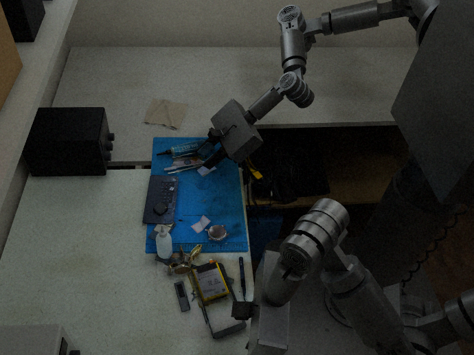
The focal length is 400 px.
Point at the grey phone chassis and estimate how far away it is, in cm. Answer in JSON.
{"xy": [157, 182], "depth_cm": 108.3}
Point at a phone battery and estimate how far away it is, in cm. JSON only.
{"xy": [206, 275], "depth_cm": 89.9}
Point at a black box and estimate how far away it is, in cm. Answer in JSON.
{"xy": [84, 146], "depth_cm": 101.7}
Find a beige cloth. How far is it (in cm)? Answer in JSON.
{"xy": [172, 115], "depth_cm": 127.6}
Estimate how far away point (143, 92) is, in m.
1.360
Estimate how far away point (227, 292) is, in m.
0.874
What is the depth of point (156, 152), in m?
1.167
